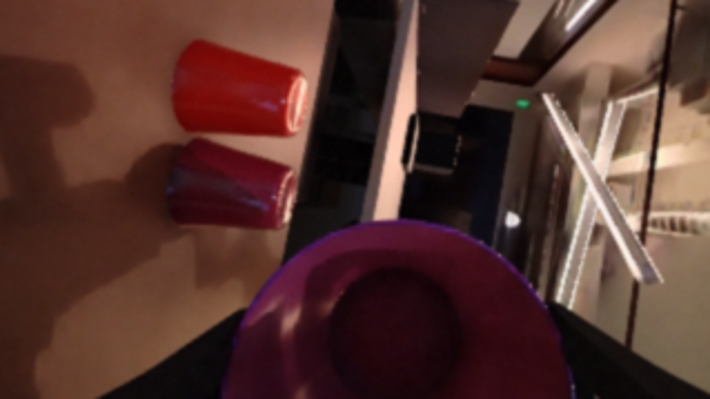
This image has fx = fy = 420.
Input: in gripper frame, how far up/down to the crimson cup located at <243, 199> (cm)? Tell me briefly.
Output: The gripper should go 7.0 cm down.
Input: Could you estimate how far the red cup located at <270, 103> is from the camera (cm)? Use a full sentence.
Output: The distance between the lens and the red cup located at <270, 103> is 30.9 cm.
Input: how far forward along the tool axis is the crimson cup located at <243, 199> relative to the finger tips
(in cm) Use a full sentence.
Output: Along where the gripper points, the separation between its tips and the crimson cup located at <243, 199> is 20.2 cm.
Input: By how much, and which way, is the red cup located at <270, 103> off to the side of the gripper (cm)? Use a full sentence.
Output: Centering the tool tip on the red cup located at <270, 103> calls for a sideways translation of 9.4 cm left.
